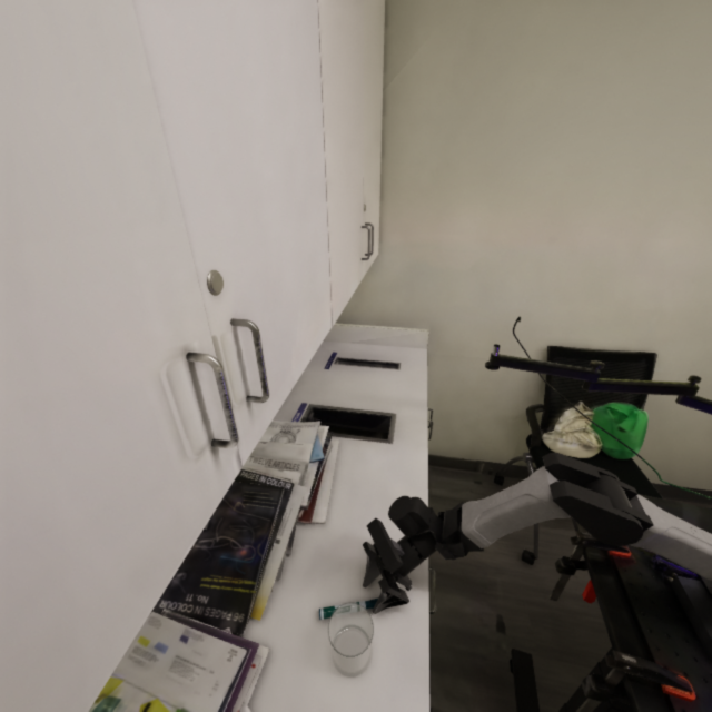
How far away does the crumpled cloth at [574, 437] sit from the point where this was shot? Roughly is fine. Tell me briefly.
=> Looks like 59 inches.
The spot at [567, 451] is how far from the camera? Roughly is fine. Tell me briefly.
=> About 60 inches.
Guess how far the clear glass cup at [345, 628] is from the lens. Roughly is fine. Tell me briefly.
=> About 26 inches from the camera.
depth of the cabinet door at [338, 134]
Roughly is fine. Tell me briefly.
=> About 28 inches.
Find the depth of the spot at [352, 387]. Roughly is fine. Answer in a sentence.
=> Its depth is about 56 inches.
What margin of depth does the spot at [432, 503] have over the spot at [144, 516]? Roughly is fine. Tell me briefly.
=> 65 inches behind.
Hey, which is nearer the camera, the spot at [193, 28] or the spot at [316, 467]? Tell me briefly.
=> Going with the spot at [193, 28].
What's the depth of the spot at [122, 30] in this frame? Roughly is fine. Tell me briefly.
=> 8 inches from the camera.
